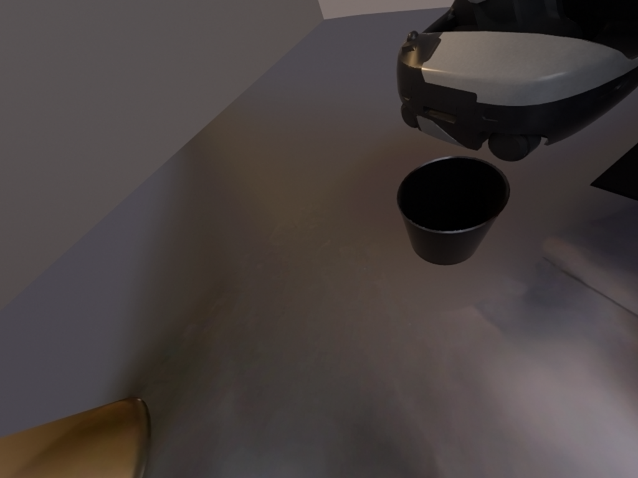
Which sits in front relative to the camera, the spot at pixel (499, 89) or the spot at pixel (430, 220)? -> the spot at pixel (499, 89)
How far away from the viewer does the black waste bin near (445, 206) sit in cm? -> around 78.9 cm
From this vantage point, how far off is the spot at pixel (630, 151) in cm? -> around 65.2 cm
